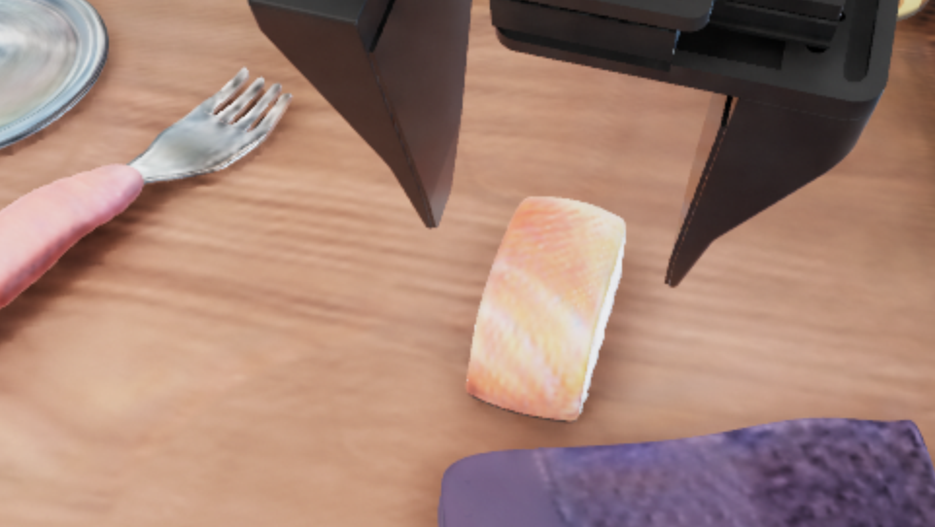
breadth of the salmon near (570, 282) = 3.1 cm
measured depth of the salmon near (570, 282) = 22.9 cm
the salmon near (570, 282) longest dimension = 5.3 cm
